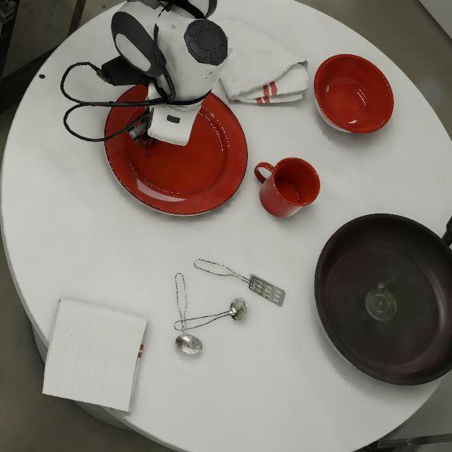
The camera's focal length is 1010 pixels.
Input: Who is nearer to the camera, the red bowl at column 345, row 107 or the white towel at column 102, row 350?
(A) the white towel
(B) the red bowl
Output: A
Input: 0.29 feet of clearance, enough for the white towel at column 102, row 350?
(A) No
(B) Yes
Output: A
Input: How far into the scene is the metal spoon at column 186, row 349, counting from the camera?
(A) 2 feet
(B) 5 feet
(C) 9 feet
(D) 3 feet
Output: B
